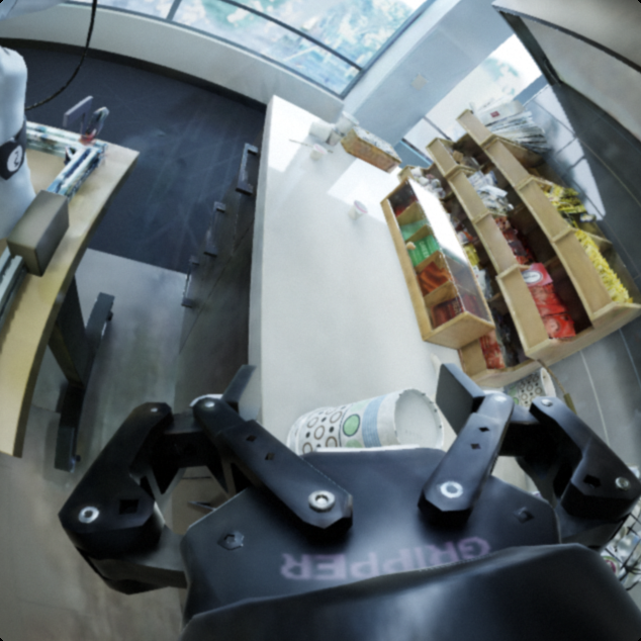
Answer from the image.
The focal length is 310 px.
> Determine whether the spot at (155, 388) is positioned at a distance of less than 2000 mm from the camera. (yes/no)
Yes.
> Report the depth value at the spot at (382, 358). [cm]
42.9 cm.
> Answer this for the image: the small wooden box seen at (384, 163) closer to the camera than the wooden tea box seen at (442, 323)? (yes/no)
No.
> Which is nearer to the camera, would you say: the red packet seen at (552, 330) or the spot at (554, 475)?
The spot at (554, 475).
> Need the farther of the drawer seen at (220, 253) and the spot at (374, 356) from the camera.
The drawer seen at (220, 253).
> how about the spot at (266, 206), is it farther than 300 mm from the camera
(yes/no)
Yes.
